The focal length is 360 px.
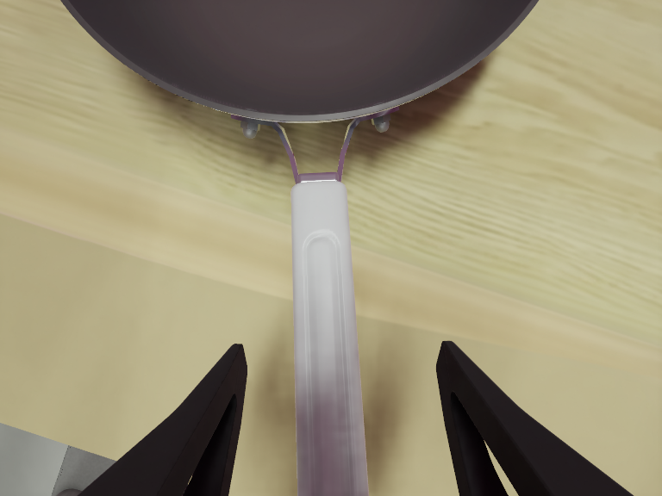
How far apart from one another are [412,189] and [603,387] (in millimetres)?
215

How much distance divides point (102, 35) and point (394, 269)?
236mm

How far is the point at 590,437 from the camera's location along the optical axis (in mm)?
283

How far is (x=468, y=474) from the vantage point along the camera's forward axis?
0.320 feet

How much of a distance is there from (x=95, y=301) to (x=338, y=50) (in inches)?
10.74

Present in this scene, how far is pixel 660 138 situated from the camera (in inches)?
11.48

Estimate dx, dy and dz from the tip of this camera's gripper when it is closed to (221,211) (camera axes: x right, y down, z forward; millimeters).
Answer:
(-89, -64, 167)

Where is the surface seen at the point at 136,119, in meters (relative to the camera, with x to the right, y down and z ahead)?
(-0.154, -0.102, 0.289)

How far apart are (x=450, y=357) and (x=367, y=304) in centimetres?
17.8

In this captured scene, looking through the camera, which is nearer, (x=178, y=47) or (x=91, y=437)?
(x=178, y=47)

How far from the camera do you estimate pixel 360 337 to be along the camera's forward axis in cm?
28.4

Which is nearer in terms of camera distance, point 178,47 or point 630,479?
point 178,47

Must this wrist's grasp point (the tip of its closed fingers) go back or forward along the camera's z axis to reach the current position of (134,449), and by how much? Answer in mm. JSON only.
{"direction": "back", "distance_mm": 46}

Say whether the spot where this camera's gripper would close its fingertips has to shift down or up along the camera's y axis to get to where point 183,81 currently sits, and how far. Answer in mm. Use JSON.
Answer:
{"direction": "up", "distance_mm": 141}

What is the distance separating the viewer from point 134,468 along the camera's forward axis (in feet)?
0.228

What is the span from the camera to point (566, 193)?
0.950 feet

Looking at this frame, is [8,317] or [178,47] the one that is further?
[8,317]

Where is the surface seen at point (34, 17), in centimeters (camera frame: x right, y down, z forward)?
(-23.7, -18.4, 29.1)

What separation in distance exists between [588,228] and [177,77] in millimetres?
321

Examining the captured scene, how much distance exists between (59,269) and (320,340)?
0.782ft

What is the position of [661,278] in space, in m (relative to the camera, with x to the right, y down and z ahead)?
(0.261, 0.024, 0.288)

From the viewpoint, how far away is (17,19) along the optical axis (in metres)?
0.291

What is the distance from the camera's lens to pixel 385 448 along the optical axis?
0.281 meters

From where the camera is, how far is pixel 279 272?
28.6 cm

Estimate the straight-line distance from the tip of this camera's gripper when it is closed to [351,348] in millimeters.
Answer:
49
